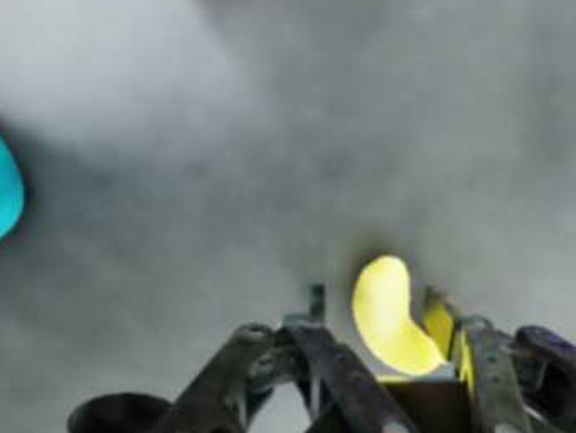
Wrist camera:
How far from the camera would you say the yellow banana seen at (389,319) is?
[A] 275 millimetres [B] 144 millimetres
[B]
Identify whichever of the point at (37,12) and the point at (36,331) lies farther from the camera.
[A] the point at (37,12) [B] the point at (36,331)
[B]
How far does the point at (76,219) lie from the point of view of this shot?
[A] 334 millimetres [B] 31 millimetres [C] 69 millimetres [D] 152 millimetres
[D]
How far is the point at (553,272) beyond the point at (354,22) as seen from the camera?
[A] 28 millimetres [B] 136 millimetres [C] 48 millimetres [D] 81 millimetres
[C]
